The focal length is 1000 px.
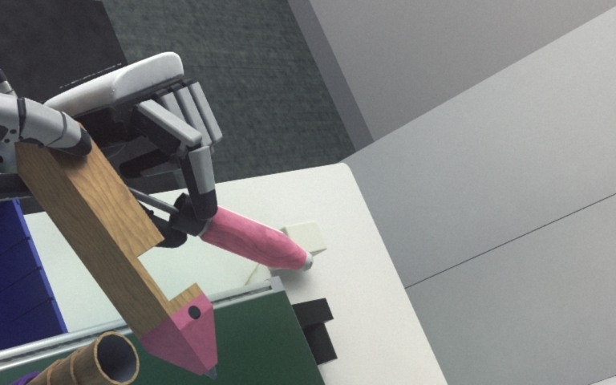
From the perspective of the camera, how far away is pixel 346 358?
73.90 inches

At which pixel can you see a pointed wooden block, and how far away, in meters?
(103, 217), 0.618 meters

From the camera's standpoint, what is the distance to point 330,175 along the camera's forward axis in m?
2.126

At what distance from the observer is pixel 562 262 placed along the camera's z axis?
246.8 cm

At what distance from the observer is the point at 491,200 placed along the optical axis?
8.403 feet

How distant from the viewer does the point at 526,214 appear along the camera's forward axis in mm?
2510

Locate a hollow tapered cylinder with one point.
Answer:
(117, 365)

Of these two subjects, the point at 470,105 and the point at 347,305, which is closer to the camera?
the point at 347,305

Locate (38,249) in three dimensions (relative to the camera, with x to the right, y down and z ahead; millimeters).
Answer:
(-387, 82, 1432)

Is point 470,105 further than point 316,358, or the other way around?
point 470,105

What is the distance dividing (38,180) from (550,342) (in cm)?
205.9

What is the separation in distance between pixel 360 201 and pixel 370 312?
0.276 meters

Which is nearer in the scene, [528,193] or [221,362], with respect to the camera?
[221,362]

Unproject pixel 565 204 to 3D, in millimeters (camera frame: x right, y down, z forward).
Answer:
(633, 29, 2452)

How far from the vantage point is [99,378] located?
898 millimetres

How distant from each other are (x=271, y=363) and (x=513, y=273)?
127.2cm

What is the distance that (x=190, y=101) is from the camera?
0.704 metres

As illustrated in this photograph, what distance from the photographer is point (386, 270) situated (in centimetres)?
212.7

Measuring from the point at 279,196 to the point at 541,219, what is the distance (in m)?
0.839

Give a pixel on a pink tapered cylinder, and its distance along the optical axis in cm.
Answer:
[269,245], 69.4 cm
